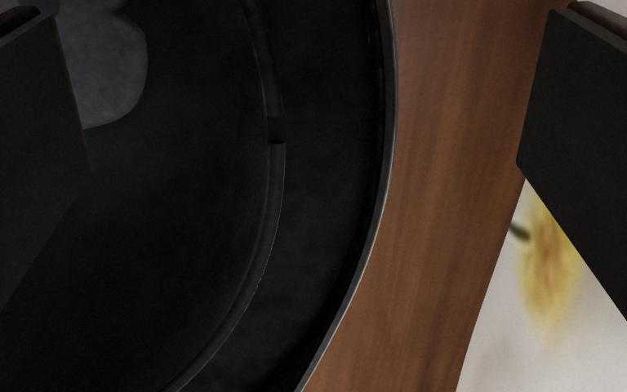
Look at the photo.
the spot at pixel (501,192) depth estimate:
27 centimeters
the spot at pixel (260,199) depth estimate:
14 centimeters
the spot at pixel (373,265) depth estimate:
29 centimeters
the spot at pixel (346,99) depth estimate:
9 centimeters
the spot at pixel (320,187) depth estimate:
10 centimeters
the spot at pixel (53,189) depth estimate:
8 centimeters
